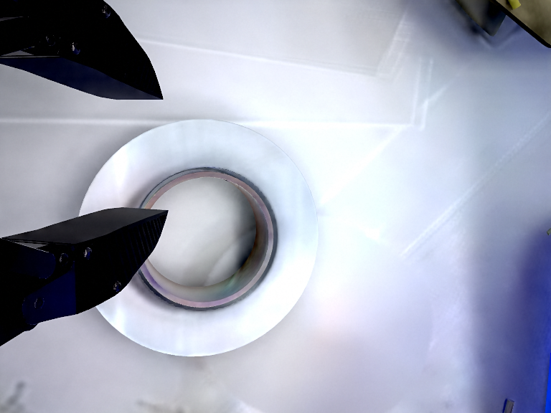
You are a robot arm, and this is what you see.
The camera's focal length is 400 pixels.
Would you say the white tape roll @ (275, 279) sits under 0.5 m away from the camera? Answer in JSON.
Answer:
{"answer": true}
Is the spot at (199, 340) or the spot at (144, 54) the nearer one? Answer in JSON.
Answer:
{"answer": "spot at (144, 54)"}
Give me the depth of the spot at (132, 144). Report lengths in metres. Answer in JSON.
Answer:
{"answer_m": 0.220}
